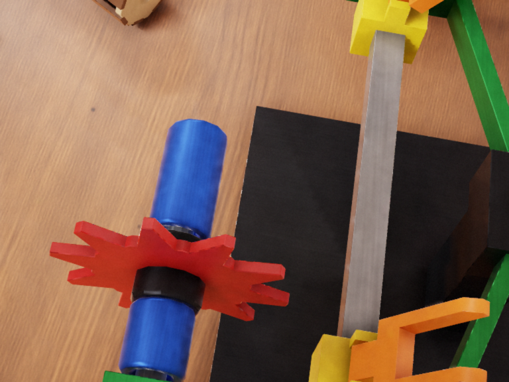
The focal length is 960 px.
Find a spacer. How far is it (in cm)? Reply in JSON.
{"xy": [193, 193], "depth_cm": 33.5}
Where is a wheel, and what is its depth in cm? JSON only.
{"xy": [185, 258], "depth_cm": 31.2}
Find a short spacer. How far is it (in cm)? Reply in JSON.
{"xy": [147, 347], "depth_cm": 31.0}
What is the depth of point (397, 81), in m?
0.368
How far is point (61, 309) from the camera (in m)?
0.452
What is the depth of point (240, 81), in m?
0.515
